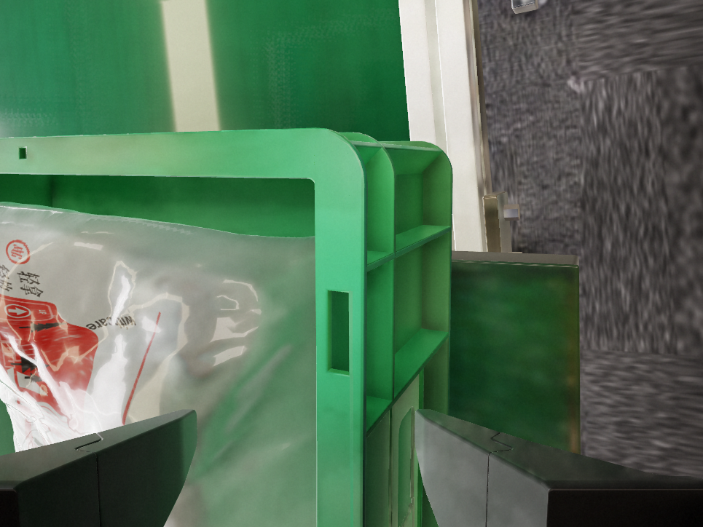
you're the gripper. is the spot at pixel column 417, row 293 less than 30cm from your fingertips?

yes

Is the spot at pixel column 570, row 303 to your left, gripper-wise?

no

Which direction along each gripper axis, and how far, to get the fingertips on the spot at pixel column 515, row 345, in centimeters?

right by 10.3cm, down by 2.8cm, forward by 12.7cm

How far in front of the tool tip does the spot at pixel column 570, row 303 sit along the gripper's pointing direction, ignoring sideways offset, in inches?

4.6in

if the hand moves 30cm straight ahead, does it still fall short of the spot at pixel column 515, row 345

no

